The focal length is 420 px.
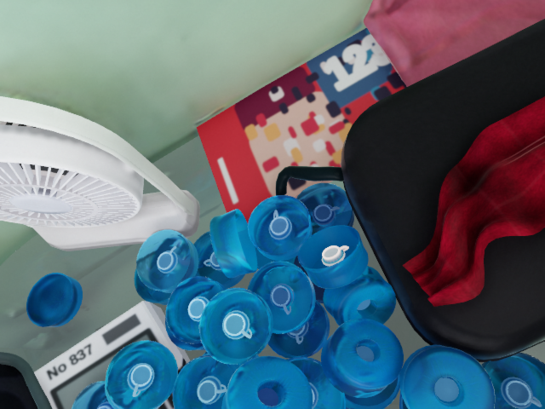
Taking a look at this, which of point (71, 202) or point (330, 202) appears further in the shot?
point (330, 202)

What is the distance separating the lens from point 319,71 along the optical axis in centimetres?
46.8

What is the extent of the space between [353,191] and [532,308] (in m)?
0.145

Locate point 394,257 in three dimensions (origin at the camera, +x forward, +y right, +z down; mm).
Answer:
(309, 90, 39)

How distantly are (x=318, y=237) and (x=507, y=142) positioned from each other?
16.2 cm

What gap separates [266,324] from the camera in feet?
1.118

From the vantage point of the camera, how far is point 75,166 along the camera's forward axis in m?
0.296

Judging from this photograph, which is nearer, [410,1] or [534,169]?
[534,169]

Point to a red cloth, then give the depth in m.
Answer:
(516, 144), 0.299 m

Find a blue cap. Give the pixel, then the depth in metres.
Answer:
(241,336), 0.329 metres

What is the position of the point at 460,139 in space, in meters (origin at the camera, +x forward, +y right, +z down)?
(0.319, 0.142, -0.049)

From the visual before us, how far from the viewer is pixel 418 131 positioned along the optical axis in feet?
1.075

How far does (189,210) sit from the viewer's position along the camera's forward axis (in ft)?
1.386

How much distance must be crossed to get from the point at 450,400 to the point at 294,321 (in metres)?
0.132

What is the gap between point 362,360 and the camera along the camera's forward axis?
302 millimetres

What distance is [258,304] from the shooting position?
0.348 metres

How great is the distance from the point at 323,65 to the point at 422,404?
0.349 m

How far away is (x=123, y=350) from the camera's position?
1.148ft

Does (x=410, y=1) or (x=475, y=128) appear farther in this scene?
(x=410, y=1)
